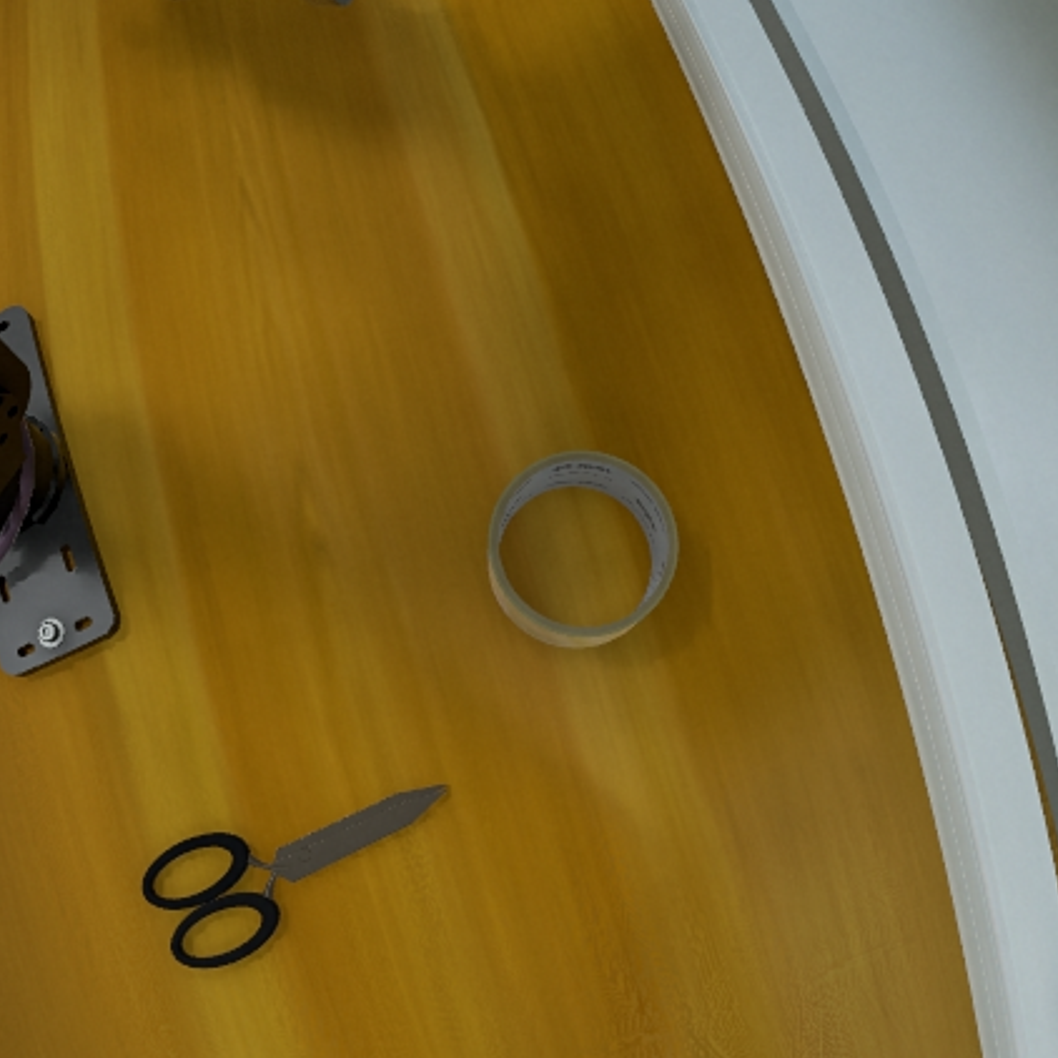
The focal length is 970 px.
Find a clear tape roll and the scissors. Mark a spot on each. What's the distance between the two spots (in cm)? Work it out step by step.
Clear tape roll: pixel (633, 497), depth ≈ 46.0 cm
Scissors: pixel (399, 806), depth ≈ 44.9 cm
Difference in the image plane ≈ 18.3 cm
Depth difference = 46.0 − 44.9 = 1.1 cm
Total distance = √(difference in the image plane² + depth difference²) = √(18.3² + 1.1²) = 18.3 cm
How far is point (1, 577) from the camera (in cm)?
45.6
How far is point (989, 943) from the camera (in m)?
0.320
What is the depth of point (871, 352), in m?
0.333
